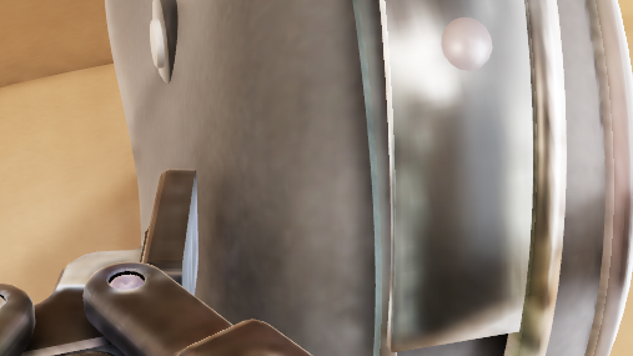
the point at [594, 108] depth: 155 millimeters
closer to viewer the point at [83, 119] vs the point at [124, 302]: The point at [124, 302]
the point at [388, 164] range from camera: 140 millimeters
